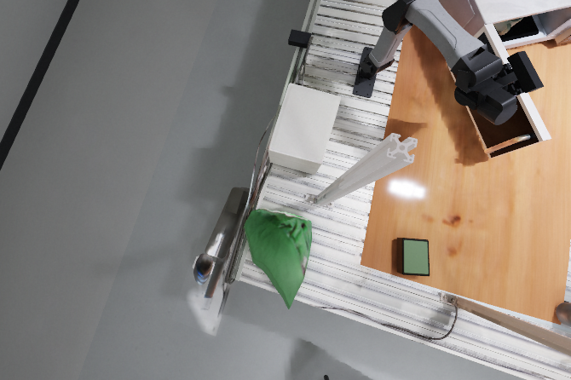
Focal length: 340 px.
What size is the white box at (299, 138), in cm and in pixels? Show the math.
Real size: about 28.6 cm
Endpoints: (291, 168), (314, 89)
Size in the image = sqrt((314 - 291)^2 + (168 - 89)^2) = 82 px
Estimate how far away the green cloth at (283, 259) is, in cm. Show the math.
Real size: about 18.5 cm
Endpoints: (250, 252), (306, 264)
Size in the image = sqrt((306 - 250)^2 + (264 - 252)^2) = 57 px
Distance from the camera = focal length * real size / size in the image = 340 * 18.5 / 57 = 110.4 cm
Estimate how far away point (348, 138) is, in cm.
121.0
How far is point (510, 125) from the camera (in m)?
0.977
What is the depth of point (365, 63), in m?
1.151
